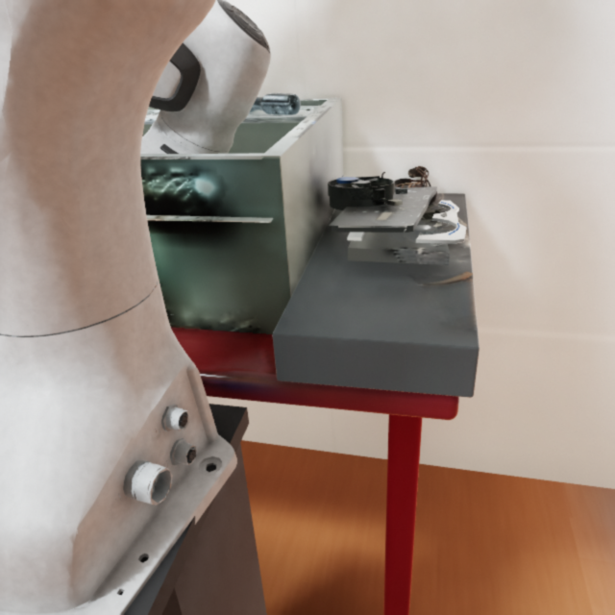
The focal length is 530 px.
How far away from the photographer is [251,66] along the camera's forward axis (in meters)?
0.54

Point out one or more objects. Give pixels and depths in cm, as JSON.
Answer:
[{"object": "grey circuit board", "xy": [408, 213], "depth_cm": 58.2}, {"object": "black cpu cooler fan", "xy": [368, 192], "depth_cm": 61.4}, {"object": "computer component", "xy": [413, 248], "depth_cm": 54.8}, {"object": "black screwdriver", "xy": [287, 104], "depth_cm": 69.5}]

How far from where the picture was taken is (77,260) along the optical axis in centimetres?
28.3

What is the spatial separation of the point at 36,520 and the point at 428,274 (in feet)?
1.36

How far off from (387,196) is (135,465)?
0.43 meters

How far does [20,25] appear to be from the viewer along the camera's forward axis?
0.22m

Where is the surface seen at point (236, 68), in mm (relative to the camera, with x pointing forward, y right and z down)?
(538, -72, -243)

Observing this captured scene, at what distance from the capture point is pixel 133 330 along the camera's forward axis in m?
0.32

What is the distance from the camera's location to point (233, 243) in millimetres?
523

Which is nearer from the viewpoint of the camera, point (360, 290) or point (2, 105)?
point (2, 105)

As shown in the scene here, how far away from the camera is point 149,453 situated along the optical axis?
33.1 cm

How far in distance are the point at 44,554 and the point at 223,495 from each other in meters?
0.18

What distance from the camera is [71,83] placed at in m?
0.24

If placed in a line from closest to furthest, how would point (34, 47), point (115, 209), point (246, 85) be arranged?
point (34, 47) → point (115, 209) → point (246, 85)

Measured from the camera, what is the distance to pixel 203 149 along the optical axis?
23.11 inches

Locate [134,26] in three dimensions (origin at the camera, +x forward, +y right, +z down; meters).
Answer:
(0.232, -0.076, -0.123)

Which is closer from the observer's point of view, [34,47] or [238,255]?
[34,47]

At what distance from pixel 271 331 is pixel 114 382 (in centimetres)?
26.4
